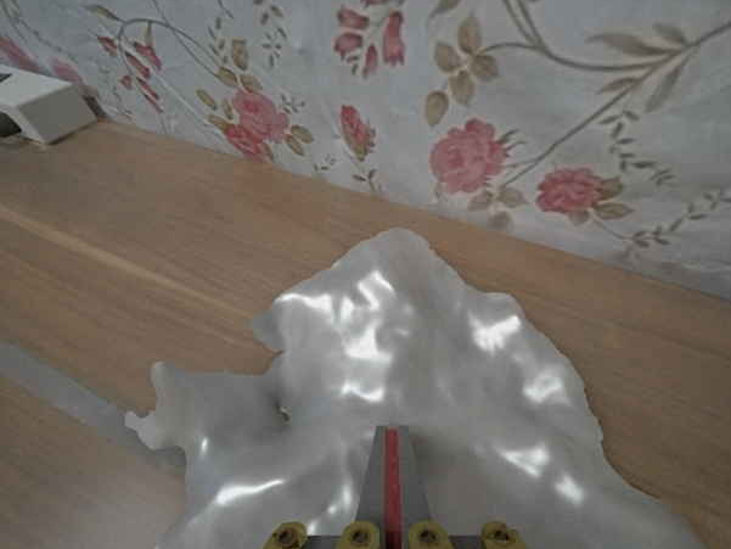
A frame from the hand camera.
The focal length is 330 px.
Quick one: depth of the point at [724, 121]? 19.8 cm
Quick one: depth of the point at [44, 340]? 24.4 cm
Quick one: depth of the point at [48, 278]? 27.8 cm
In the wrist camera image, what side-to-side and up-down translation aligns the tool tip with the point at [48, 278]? 29.2 cm to the left and 6.9 cm up
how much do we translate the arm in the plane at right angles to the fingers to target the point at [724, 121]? 20.2 cm to the right and 17.0 cm up
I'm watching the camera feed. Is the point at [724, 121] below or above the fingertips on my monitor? above
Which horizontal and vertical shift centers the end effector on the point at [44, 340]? 25.9 cm to the left and 2.6 cm up
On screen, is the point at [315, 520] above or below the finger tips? below
